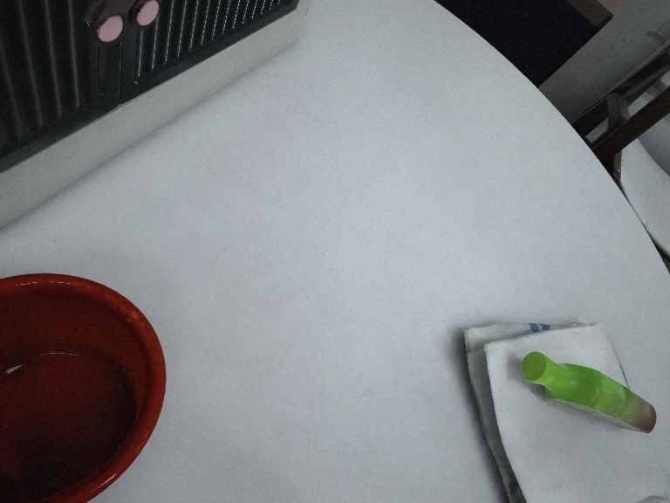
Which lies at a shorter distance from the camera: pixel x=342, y=143 or pixel x=507, y=132?
Answer: pixel x=342, y=143
Which lies at a shorter distance from the camera: pixel x=643, y=451 or pixel x=106, y=157?
Answer: pixel x=106, y=157
Which lies at a shorter distance from the camera: pixel x=153, y=489 or pixel x=39, y=299?
Answer: pixel x=39, y=299
Estimate how far from the lens pixel x=571, y=228 is. [inches]
Answer: 19.8
So how far is pixel x=643, y=451 from pixel x=507, y=132? [inches]
Answer: 13.7
